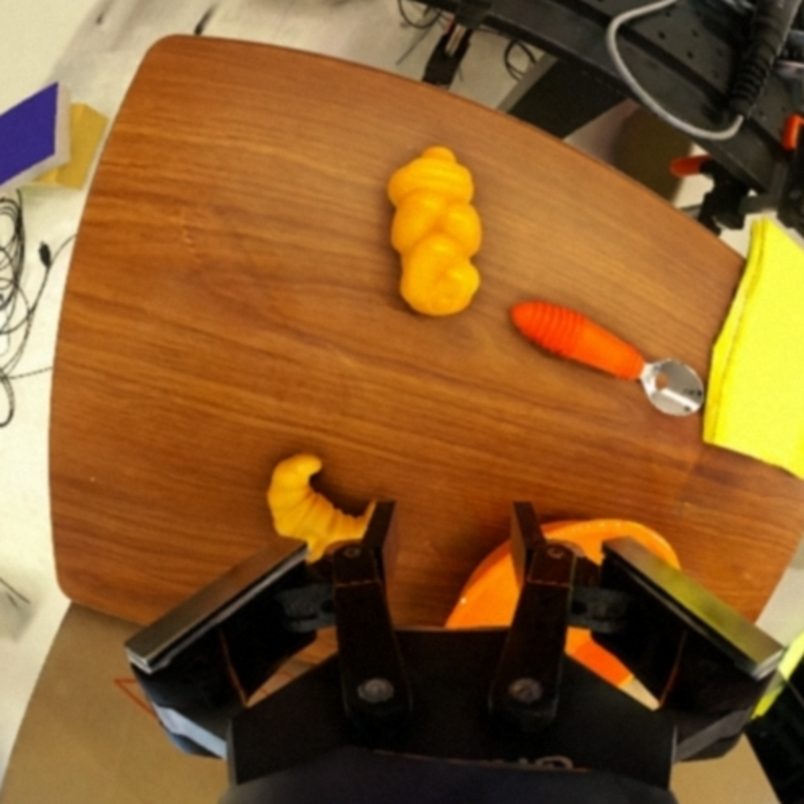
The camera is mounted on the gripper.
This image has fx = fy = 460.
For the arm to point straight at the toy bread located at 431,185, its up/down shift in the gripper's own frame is 13.4 cm up.
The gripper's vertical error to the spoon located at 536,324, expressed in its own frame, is 7.2 cm up.
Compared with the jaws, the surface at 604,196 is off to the right.
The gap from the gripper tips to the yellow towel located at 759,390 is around 24.1 cm.
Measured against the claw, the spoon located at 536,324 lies right.
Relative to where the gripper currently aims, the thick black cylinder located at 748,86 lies 20.5 cm right and 26.2 cm up.
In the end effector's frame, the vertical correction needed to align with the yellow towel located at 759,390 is 3.8 cm up.
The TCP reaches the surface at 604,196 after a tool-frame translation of 8.0 cm right, 14.5 cm up and 8.9 cm forward.
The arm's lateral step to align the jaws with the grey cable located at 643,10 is 12.5 cm right.
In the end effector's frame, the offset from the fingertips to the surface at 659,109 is 11.8 cm right, 20.8 cm up and 9.1 cm forward.
